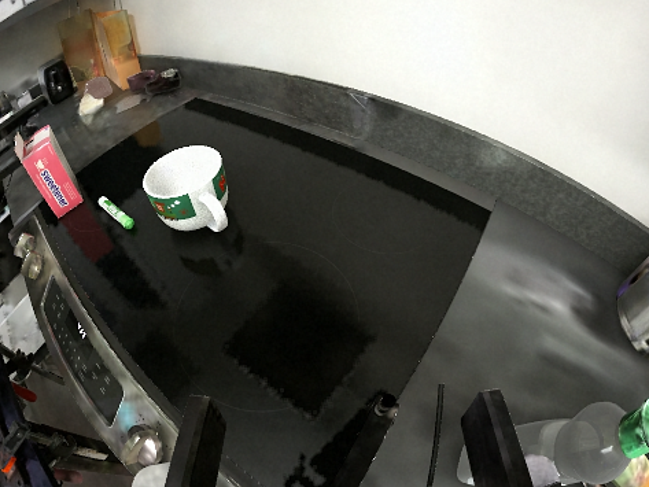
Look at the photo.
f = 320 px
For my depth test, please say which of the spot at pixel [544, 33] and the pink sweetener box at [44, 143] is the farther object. The pink sweetener box at [44, 143] is farther.
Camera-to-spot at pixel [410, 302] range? It's 0.384m away.
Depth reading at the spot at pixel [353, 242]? Around 0.447m.
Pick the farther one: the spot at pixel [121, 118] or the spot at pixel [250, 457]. Looks like the spot at pixel [121, 118].
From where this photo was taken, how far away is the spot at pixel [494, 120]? Approximately 0.451m.
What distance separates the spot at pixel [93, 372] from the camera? Approximately 0.337m.
